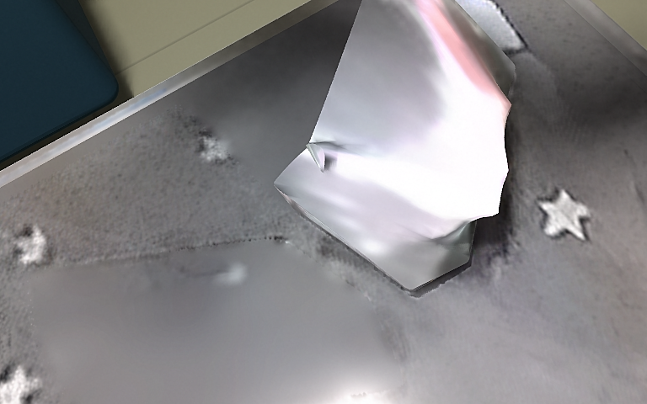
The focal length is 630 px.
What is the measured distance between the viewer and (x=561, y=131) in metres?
0.356

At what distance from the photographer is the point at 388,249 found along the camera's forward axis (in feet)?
1.041

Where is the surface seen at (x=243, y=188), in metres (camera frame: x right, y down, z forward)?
(-0.047, -0.008, 0.377)

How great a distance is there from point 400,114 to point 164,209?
0.537 feet

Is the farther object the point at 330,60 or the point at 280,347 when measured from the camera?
the point at 330,60

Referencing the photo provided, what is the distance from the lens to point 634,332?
0.302 m

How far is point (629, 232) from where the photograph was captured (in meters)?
0.323

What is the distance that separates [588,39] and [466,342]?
0.199 meters

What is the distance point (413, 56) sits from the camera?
30.8 cm

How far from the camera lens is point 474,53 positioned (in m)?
0.345

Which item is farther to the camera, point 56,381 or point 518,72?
point 518,72

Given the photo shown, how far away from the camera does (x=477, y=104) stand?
0.995 feet

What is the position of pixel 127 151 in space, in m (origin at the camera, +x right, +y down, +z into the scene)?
(-0.125, -0.033, 0.405)

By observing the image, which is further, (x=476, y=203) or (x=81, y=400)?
(x=81, y=400)

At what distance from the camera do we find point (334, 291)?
1.109 ft

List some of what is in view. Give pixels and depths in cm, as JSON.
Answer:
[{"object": "crumpled plastic bag", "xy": [419, 89], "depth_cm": 29.9}]

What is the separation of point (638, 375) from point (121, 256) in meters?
0.280

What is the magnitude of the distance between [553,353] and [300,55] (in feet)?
0.780
